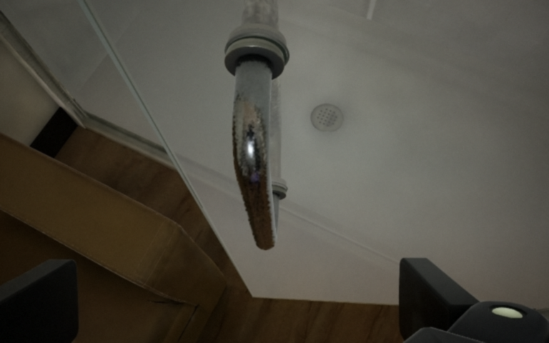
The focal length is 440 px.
The real-world distance between the spot at pixel (x=129, y=152) and the spot at pixel (x=331, y=303) is approximately 83.1cm.
The spot at pixel (x=442, y=324) lies at a distance from the spot at pixel (x=74, y=331) of about 9.2cm.
Looking through the camera, the spot at pixel (x=129, y=152) is about 150.1cm away.
The spot at pixel (x=83, y=334) sits deeper in the scene than the spot at pixel (x=442, y=324), by 73.0cm.
The distance from the camera to the spot at pixel (x=164, y=158) exceeds that to the spot at pixel (x=244, y=38) by 122.2cm.
